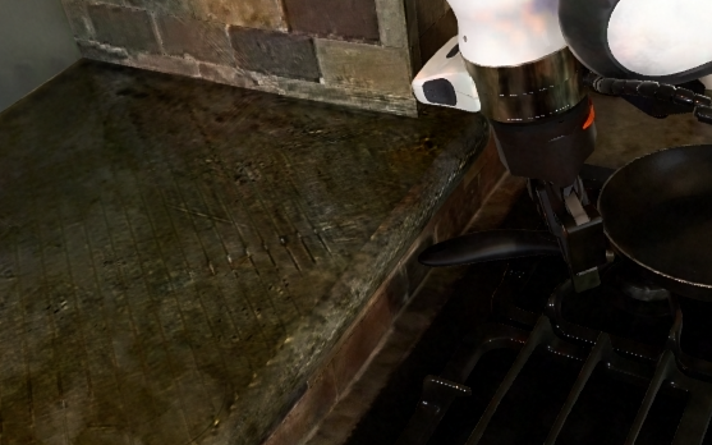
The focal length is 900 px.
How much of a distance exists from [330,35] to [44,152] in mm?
291

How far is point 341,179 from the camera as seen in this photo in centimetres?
73.4

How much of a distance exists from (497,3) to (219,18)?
14.17 inches

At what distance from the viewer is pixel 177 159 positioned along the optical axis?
0.80 metres

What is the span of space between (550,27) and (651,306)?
12.92 inches

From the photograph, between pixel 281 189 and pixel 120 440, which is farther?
pixel 281 189

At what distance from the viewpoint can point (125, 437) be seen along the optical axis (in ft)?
1.78

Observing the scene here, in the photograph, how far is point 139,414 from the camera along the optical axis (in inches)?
21.85

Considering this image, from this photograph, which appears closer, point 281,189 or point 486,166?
point 281,189

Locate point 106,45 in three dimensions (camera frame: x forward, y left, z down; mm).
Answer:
(967, 268, -189)

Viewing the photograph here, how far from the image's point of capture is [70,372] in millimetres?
595

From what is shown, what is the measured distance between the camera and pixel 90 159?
819mm

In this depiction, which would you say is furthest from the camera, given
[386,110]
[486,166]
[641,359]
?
[486,166]

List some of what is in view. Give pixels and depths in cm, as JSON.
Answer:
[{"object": "frying pan", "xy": [674, 207], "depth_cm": 82.0}]

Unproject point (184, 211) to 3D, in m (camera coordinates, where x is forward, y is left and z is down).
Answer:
(0.729, 0.140, -0.008)

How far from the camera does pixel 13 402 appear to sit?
580mm

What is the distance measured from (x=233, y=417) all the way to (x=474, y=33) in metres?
0.29

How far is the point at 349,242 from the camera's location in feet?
2.18
